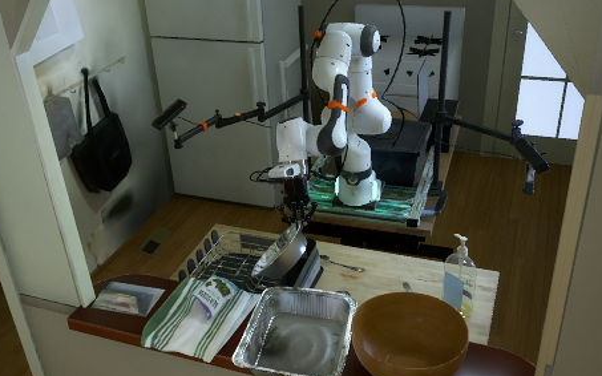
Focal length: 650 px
In terms of depth, which comes first from the camera: the flat rectangular sheet @ (129, 304) or pixel (598, 210)? Reply in plain English.

Comparing how far the flat rectangular sheet @ (129, 304) and pixel (598, 210) are from the camera, the nearer is pixel (598, 210).

In terms of depth, which comes first from the camera: the large wooden bowl @ (382, 339) or the clear pump bottle @ (457, 290)? Reply in plain English.

Comparing how far the large wooden bowl @ (382, 339) and the clear pump bottle @ (457, 290) are from the camera, the nearer is the large wooden bowl.

what depth is pixel (314, 308) at
Reply in plain English.

The z-distance from the camera to pixel (314, 308) is 1.8 meters.

Distance, the large wooden bowl @ (382, 339) to the striped cloth towel @ (185, 334)? Reply in plain English.

Measured in 3D, the distance from the large wooden bowl @ (382, 339) to the striped cloth towel @ (185, 334) is 0.5 meters.

Estimate the distance between the camera and the round metal pan @ (279, 261). Reply in plain English.

Looking through the camera, the round metal pan @ (279, 261) is about 1.9 meters away.

What's the distance from my viewpoint to pixel (214, 306)? Reply in plain English.

The distance between the camera and pixel (214, 306) comes out to 1.8 meters.

camera to the large foil tray @ (295, 326) distance pls
Reply in plain English.

As far as I can tell, the large foil tray @ (295, 326) is 1.8 meters from the camera.

Camera distance of pixel (582, 340)? Reply in plain English.

The distance from the camera to pixel (582, 340) is 1.3 meters.

